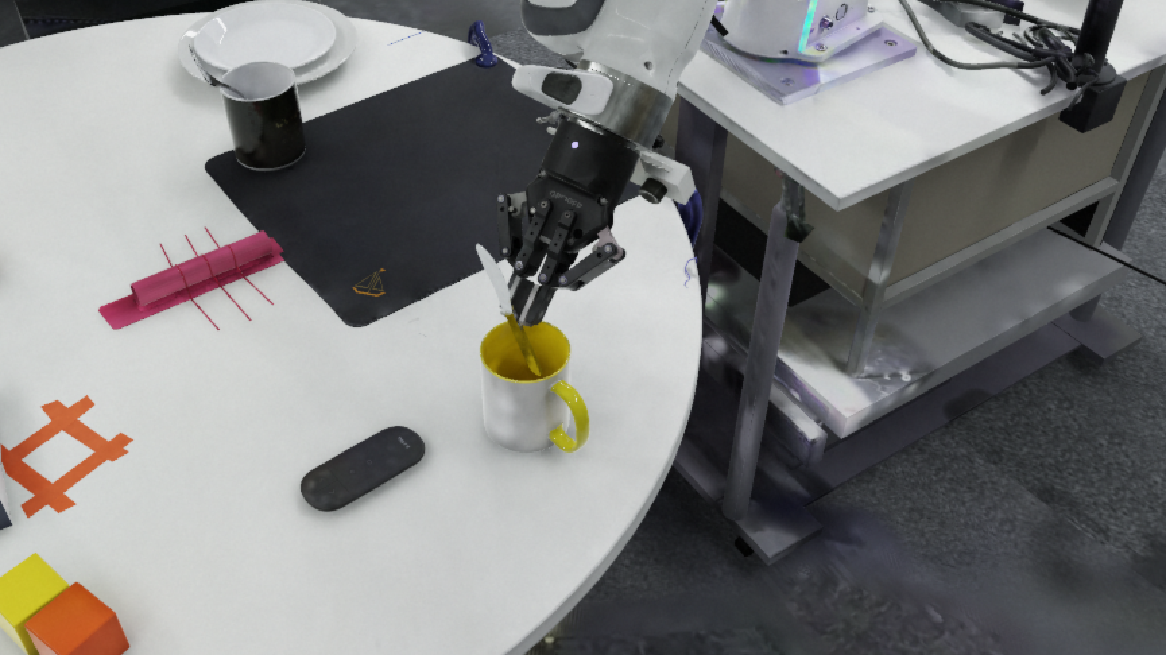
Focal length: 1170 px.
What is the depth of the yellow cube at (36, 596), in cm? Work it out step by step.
True span: about 6.5 cm
Edges: (3, 629), (60, 575)
Span in the image = sqrt((60 - 3)^2 + (629 - 575)^2) = 79 px
Distance = focal length * true span / span in the image = 1170 * 6.5 / 79 = 96.3 cm
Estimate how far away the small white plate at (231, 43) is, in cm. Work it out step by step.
True span: about 18.9 cm
Edges: (194, 39), (335, 33)
Span in the image = sqrt((335 - 194)^2 + (39 - 33)^2) = 141 px
Distance = focal length * true span / span in the image = 1170 * 18.9 / 141 = 156.8 cm
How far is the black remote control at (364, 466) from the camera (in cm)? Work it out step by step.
True span: about 11.9 cm
Edges: (306, 500), (418, 436)
Span in the image = sqrt((418 - 306)^2 + (500 - 436)^2) = 129 px
Distance = focal length * true span / span in the image = 1170 * 11.9 / 129 = 107.9 cm
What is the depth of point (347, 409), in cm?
112.3
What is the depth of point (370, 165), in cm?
141.7
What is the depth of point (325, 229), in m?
1.324
